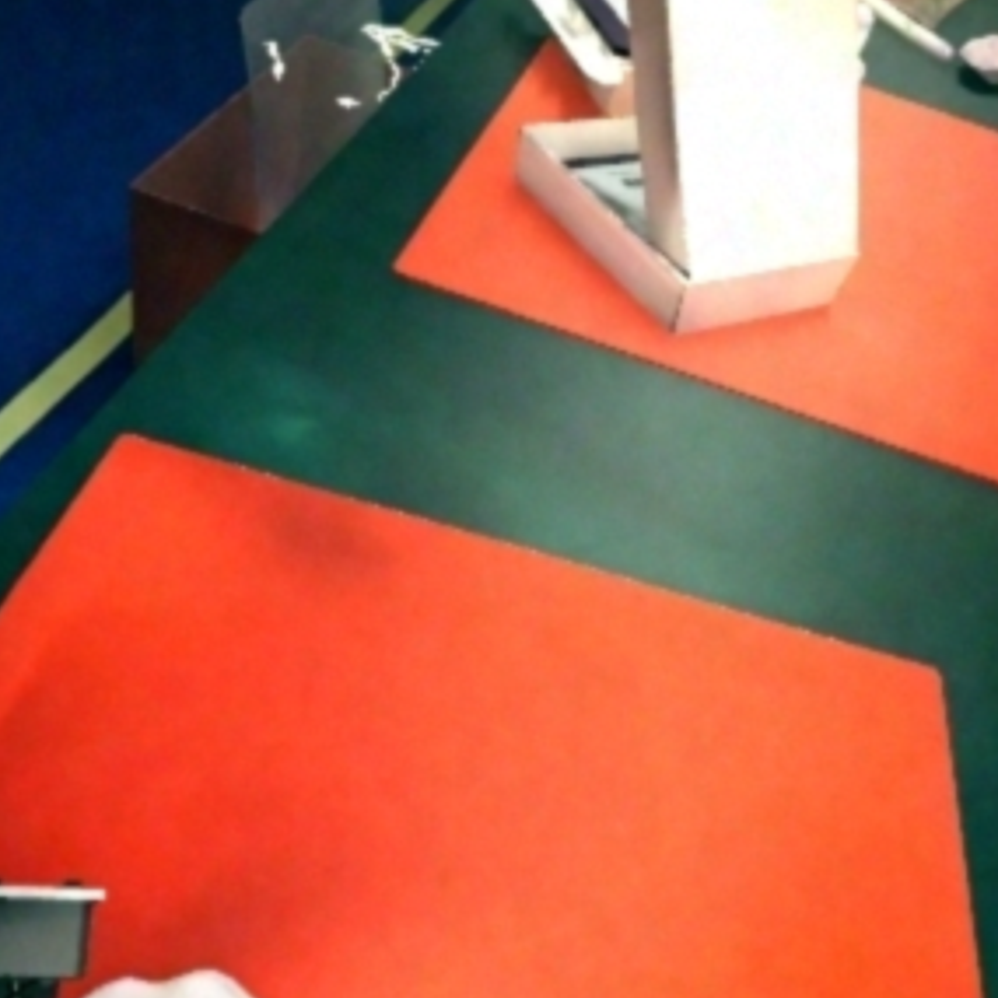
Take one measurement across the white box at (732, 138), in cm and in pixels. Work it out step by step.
Real size ≈ 19.3 cm
Endpoints: (518, 138), (857, 138)
Size in pixels = 857 - 518 = 339 px
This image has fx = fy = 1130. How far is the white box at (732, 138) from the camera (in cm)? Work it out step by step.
Depth = focal length · real size / size in pixels = 1130 · 19.3 / 339 = 64.3 cm
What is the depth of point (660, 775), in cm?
42.4
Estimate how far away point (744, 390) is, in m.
0.60
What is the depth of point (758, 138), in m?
0.60
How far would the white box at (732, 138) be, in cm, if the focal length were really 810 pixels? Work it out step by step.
Depth = focal length · real size / size in pixels = 810 · 19.3 / 339 = 46.1 cm
